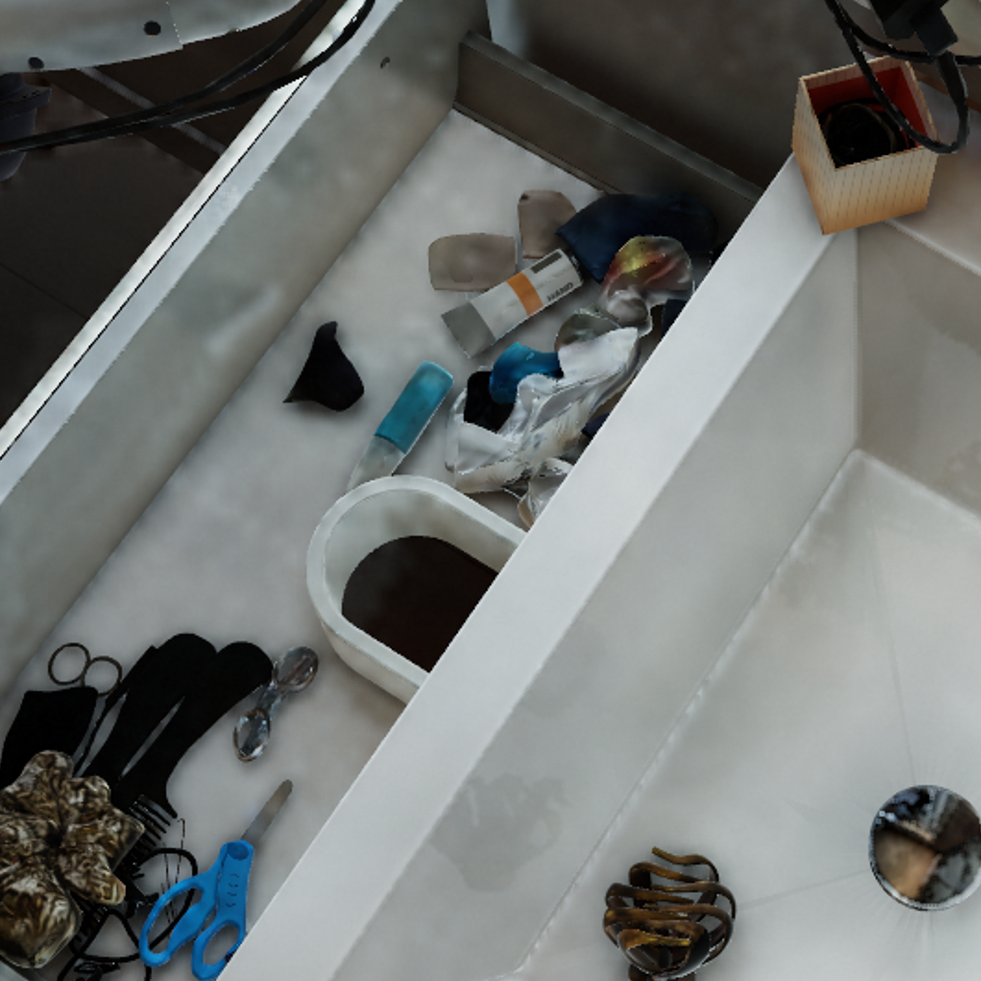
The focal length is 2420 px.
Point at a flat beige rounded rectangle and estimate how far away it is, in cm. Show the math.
Pixel: (490, 254)
Endpoints: (428, 262), (516, 262)
Span in the image = 516 - 428 = 88 px
Real span: about 6.3 cm
Depth = focal length * real span / span in the image = 2420 * 6.3 / 88 = 173.2 cm
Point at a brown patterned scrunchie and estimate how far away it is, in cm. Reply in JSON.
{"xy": [26, 861], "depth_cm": 146.2}
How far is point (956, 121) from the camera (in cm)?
146.3
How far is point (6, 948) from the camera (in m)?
1.46
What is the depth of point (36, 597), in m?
1.54
